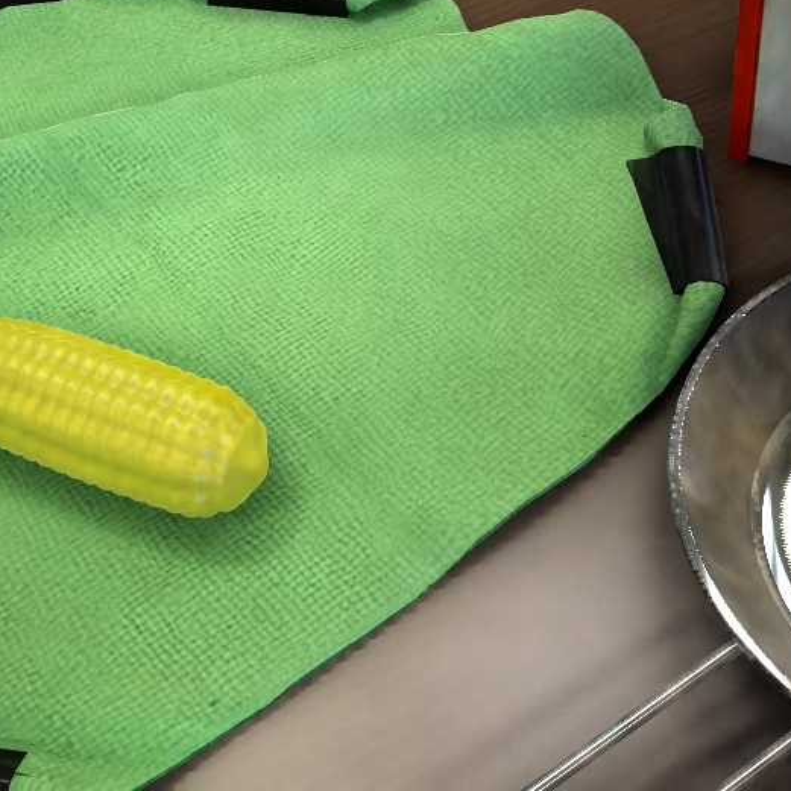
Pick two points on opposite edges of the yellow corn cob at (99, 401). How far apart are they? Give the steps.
Actual size ≈ 3.2 cm
Opposite edges: (73, 477), (119, 347)
Apparent size = √((119 - 73)² + (477 - 347)²) = 138 px
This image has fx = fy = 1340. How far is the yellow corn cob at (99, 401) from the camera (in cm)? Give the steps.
Depth = focal length · actual size / apparent size = 1340 · 3.2 / 138 = 31.1 cm
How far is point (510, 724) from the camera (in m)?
0.273
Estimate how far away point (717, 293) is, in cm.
32.6
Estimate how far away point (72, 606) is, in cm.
30.3
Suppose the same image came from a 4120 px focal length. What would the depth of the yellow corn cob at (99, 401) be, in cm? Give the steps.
Depth = focal length · actual size / apparent size = 4120 · 3.2 / 138 = 95.5 cm
